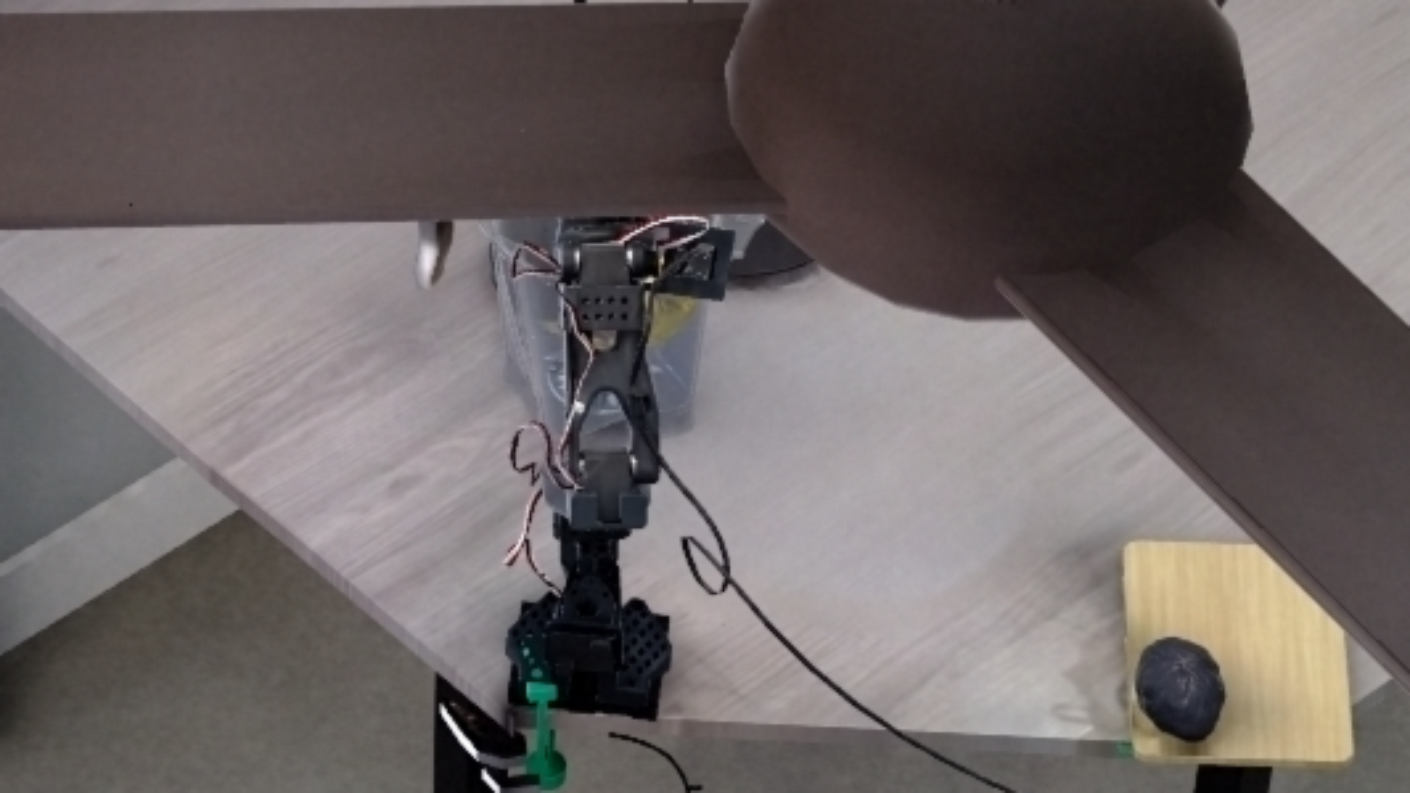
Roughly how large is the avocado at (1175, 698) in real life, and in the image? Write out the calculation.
Real size ≈ 6.5 cm
Edge pixels: (1164, 732), (1194, 642)
Size in pixels = √((1194 − 1164)² + (732 − 642)²) = 95 px
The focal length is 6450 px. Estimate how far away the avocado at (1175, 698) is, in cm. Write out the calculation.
Depth = focal length × real size ÷ size in pixels = 6450 × 6.5 ÷ 95 = 441.3 cm
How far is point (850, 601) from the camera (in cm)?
441.0
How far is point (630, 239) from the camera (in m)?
4.181
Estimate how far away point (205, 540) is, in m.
5.423
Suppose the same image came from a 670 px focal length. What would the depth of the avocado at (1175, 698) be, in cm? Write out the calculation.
Depth = focal length × real size ÷ size in pixels = 670 × 6.5 ÷ 95 = 45.8 cm
